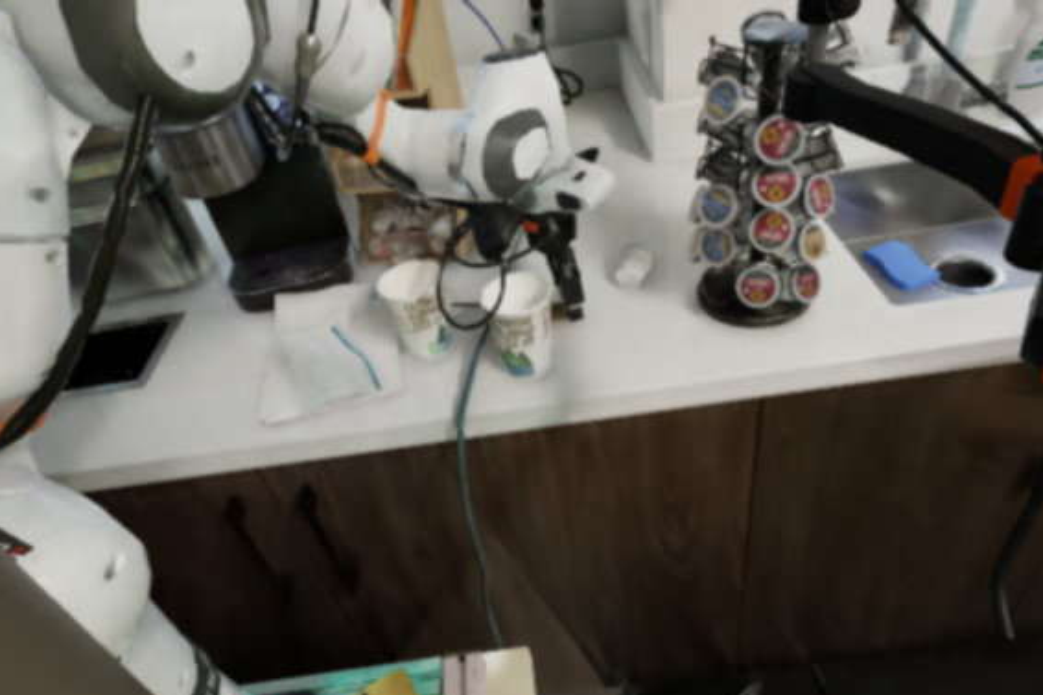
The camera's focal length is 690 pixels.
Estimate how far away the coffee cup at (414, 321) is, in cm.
91.5
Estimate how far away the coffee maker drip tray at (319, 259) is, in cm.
109.3
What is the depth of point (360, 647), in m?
1.216
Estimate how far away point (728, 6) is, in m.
1.130
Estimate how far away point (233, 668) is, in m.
1.245
